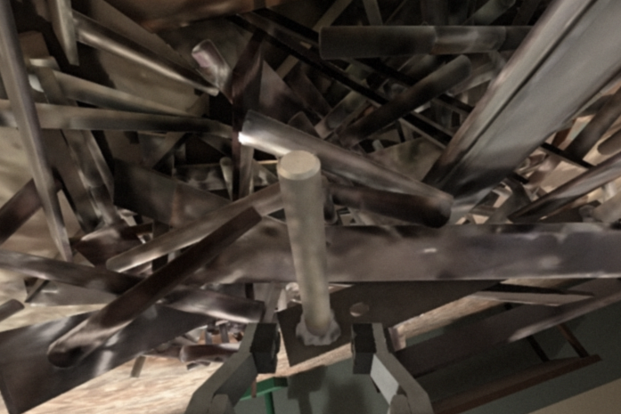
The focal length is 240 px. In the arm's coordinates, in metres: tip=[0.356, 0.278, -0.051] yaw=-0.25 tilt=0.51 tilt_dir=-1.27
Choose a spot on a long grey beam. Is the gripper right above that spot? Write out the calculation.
Long grey beam: pixel (570, 8)
Spot straight below the gripper: (311, 313)
Error right in the image ≈ 0.138 m
Error up in the image ≈ 0.097 m
Image right, in the arm's axes = (cos(yaw), sin(yaw)) = (cos(-0.25), sin(-0.25)) = (0.969, -0.247)
Image up, in the arm's axes = (-sin(yaw), cos(yaw)) = (0.247, 0.969)
Move = error right × image right + error up × image up = 0.138 × (0.969, -0.247) + 0.097 × (0.247, 0.969) = (0.158, 0.060) m
Goal = tip + move = (0.356, 0.278) + (0.158, 0.060) = (0.514, 0.338) m
Distance to move = √(0.158² + 0.060²) = 0.169 m
Lined up (within 0.02 m)? 0.169 ≥ 0.02, so no
